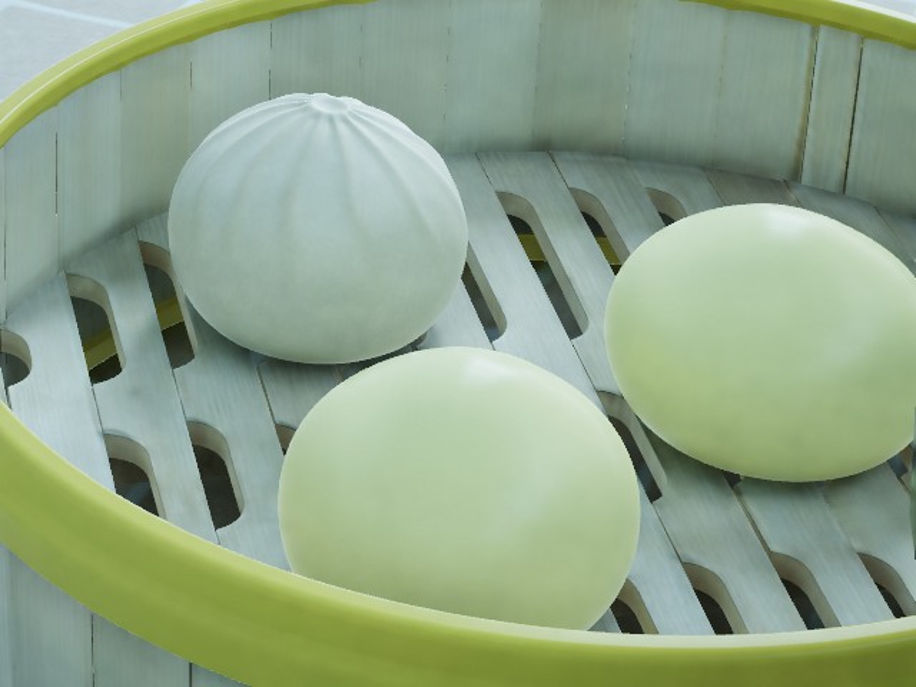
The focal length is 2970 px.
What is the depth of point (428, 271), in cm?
49.4
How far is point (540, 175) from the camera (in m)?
0.569
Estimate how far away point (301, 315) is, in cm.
48.9
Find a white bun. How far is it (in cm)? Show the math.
Location: (314, 245)
Edge pixels: (167, 228), (468, 228)
Apparent size = 468 - 167 = 301 px
Physical size ≈ 5.1 cm
Distance from the camera = focal length · physical size / apparent size = 2970 · 5.1 / 301 = 50.3 cm
